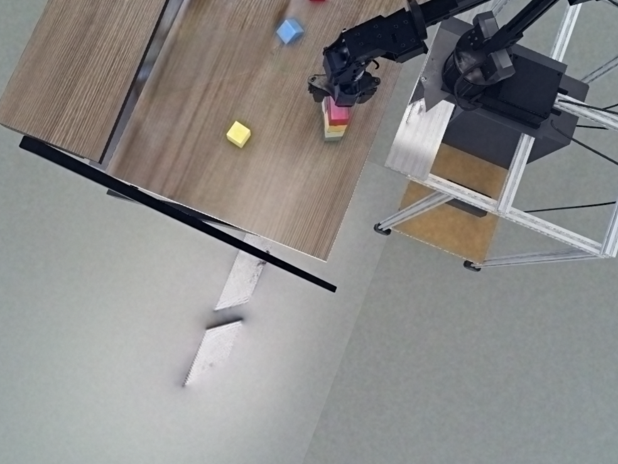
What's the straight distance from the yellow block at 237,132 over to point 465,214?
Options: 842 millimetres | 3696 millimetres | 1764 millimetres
842 millimetres
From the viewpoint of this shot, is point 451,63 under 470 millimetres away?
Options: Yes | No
No
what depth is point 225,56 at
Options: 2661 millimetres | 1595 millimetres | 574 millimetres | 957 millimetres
957 millimetres
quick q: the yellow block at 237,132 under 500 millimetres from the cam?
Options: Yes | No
No
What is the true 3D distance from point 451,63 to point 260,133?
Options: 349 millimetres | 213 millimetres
349 millimetres
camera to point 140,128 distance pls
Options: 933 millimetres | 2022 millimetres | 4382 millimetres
933 millimetres
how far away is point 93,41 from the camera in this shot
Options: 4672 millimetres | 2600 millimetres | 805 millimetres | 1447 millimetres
805 millimetres
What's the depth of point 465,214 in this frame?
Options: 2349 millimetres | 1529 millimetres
1529 millimetres
